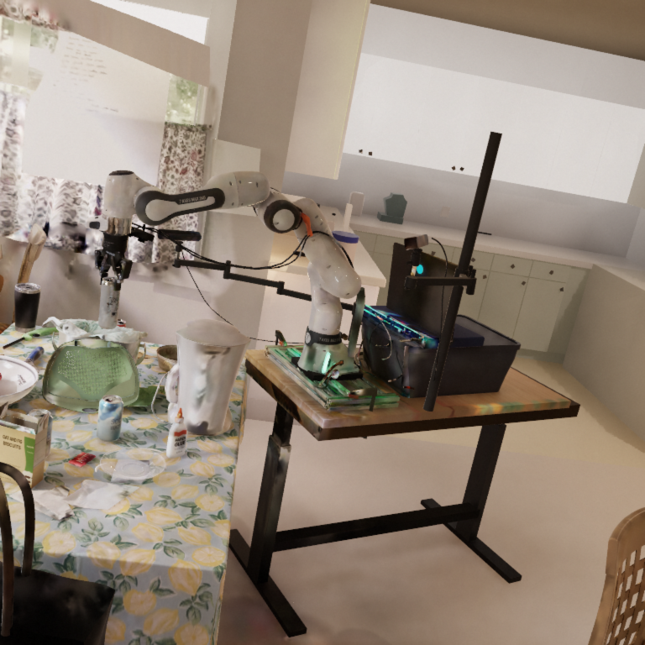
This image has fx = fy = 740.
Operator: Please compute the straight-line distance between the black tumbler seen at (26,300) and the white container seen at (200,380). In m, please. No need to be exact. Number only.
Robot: 0.9
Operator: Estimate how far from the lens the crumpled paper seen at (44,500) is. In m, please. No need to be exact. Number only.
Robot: 1.8
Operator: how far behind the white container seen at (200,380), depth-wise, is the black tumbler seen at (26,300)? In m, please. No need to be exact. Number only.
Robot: 0.5
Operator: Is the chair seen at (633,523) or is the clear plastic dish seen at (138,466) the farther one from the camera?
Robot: clear plastic dish
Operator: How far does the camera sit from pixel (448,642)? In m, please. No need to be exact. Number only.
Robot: 2.7
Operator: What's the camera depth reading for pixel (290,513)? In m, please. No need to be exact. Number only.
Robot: 3.3
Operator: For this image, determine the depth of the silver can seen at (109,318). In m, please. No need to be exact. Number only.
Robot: 2.3
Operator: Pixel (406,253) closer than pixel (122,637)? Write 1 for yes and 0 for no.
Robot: 0
